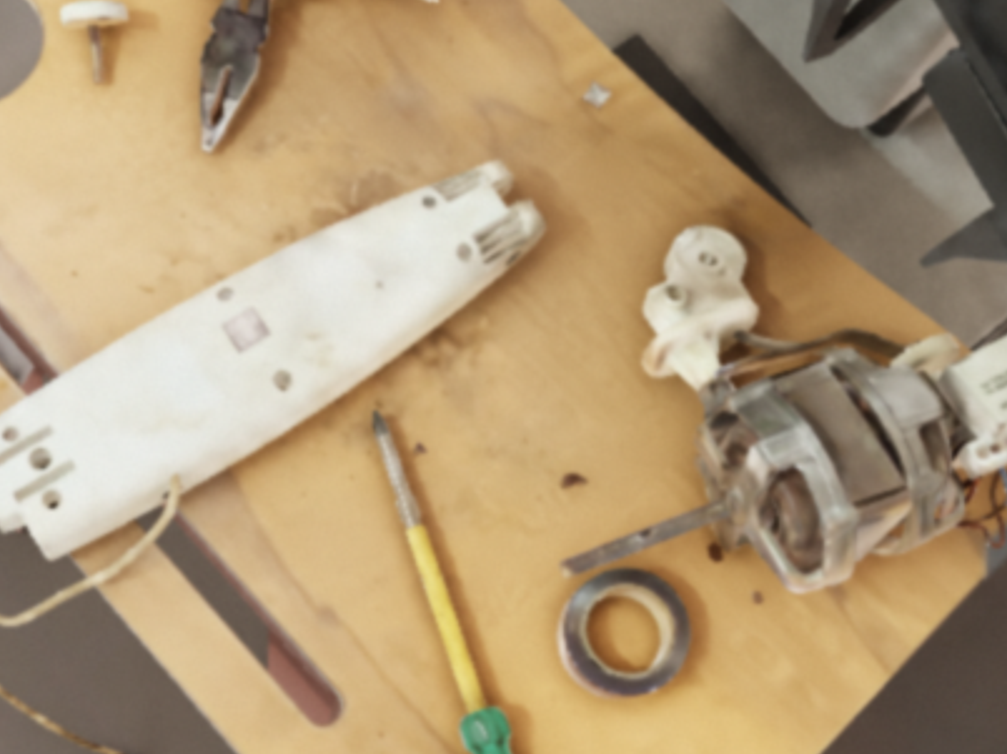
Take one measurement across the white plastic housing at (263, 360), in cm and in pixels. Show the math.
Physical size ~ 7.2 cm
Opposite edges: (217, 283), (300, 421)
Apparent size = sqrt((300 - 217)**2 + (421 - 283)**2) = 161 px
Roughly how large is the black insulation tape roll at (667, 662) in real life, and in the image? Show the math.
Physical size ~ 6.0 cm
Opposite edges: (576, 683), (671, 588)
Apparent size = sqrt((671 - 576)**2 + (683 - 588)**2) = 134 px
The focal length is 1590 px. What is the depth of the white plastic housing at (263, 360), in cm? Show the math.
Distance = focal length * physical size / apparent size = 1590 * 7.2 / 161 = 71.1 cm
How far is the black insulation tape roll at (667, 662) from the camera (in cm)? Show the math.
Distance = focal length * physical size / apparent size = 1590 * 6.0 / 134 = 71.2 cm
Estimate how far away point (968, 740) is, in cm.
124.7
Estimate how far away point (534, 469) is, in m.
0.74
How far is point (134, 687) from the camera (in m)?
1.19
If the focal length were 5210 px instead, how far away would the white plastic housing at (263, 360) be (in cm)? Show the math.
Distance = focal length * physical size / apparent size = 5210 * 7.2 / 161 = 233.0 cm
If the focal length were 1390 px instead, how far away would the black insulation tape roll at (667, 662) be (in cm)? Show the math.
Distance = focal length * physical size / apparent size = 1390 * 6.0 / 134 = 62.2 cm
